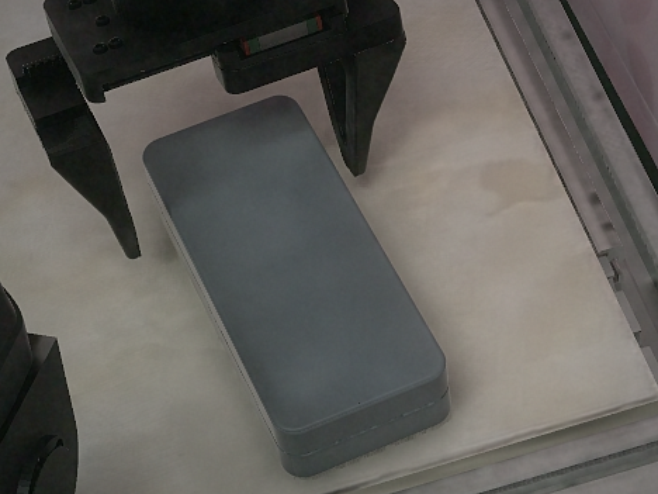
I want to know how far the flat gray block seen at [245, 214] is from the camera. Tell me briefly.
I'd estimate 79.9 cm.

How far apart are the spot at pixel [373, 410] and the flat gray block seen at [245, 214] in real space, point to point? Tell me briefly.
Roughly 10.6 cm in a straight line.

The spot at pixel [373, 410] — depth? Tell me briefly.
Roughly 73.9 cm from the viewpoint.

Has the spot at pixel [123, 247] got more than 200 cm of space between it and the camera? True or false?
false

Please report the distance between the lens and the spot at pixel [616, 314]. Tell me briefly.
I'd say 78.8 cm.

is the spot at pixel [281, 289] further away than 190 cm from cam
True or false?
false

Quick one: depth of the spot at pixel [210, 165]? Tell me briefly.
Somewhere near 81.8 cm.

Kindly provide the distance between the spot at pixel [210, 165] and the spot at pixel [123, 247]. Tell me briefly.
Somewhere around 5.0 cm.

